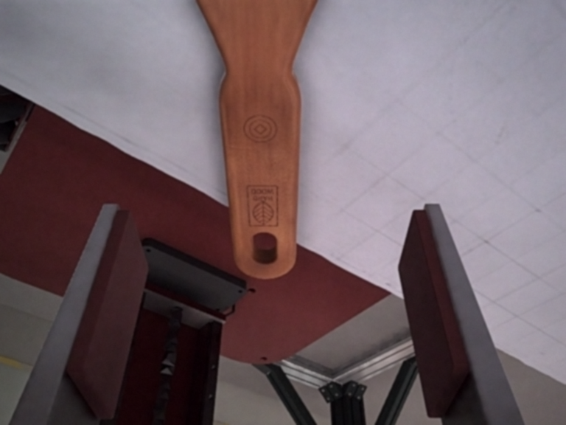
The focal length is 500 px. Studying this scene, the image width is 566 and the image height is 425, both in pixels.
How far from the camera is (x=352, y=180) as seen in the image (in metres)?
0.18

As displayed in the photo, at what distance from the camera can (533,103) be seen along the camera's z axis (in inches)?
6.21

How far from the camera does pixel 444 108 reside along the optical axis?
159 millimetres

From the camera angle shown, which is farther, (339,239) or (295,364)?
(295,364)

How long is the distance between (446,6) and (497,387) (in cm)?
9.9

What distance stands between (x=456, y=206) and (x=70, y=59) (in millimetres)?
143

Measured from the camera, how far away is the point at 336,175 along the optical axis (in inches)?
7.05

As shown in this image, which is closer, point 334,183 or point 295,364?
point 334,183

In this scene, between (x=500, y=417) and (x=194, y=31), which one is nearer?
(x=500, y=417)

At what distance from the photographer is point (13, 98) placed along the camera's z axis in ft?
2.46

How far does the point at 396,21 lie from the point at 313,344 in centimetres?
147.6

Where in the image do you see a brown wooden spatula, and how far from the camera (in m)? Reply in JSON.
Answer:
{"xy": [247, 32], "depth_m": 0.132}

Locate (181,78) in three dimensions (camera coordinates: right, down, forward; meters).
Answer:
(-0.031, -0.041, 0.152)

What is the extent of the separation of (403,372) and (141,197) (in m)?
1.17

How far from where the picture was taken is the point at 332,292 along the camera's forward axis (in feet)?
2.47

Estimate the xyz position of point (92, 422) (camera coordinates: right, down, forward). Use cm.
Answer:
(-4.0, 4.4, 10.4)

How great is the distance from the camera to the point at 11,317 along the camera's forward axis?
1444 millimetres

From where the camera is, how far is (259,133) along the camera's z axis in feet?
0.51
